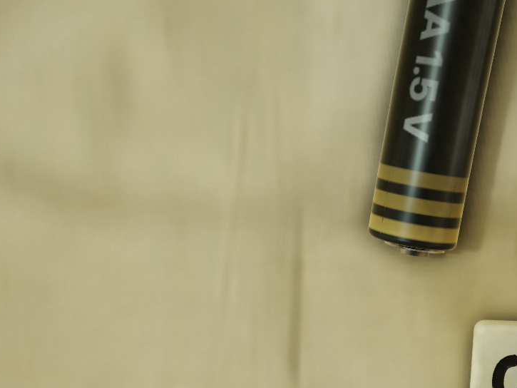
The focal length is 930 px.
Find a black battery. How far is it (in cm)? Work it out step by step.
Pixel: (438, 43)
Edge pixels: (391, 93), (481, 111)
Size in the image = √((481 − 391)² + (111 − 93)²) = 92 px
True size ≈ 1.4 cm
Distance from the camera = focal length × true size ÷ size in the image = 930 × 1.4 ÷ 92 = 14.2 cm
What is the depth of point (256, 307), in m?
0.16
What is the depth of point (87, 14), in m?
0.15
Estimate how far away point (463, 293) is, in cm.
16.1
